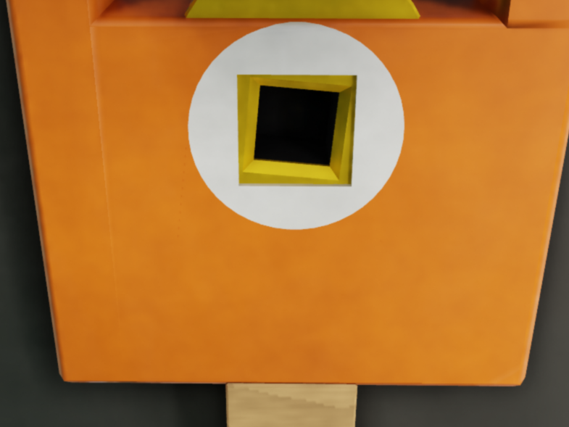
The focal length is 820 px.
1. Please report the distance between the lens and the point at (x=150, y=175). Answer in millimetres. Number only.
98
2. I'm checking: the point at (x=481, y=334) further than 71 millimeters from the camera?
yes
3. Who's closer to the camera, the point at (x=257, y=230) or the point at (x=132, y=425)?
point at (x=257, y=230)
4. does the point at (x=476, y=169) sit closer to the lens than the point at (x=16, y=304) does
yes
